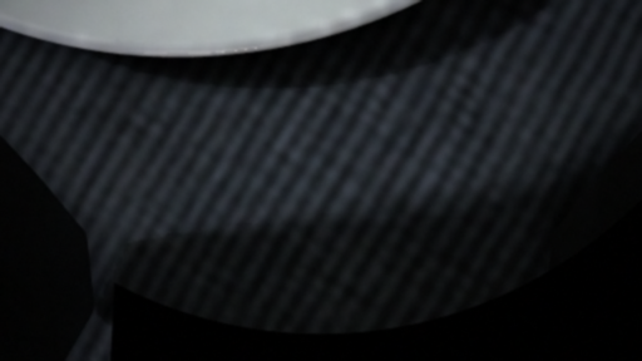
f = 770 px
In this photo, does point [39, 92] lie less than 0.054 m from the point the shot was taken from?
No.
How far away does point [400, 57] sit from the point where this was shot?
About 0.109 m.
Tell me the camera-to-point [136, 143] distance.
About 0.110 m.
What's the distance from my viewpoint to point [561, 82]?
About 0.109 m.
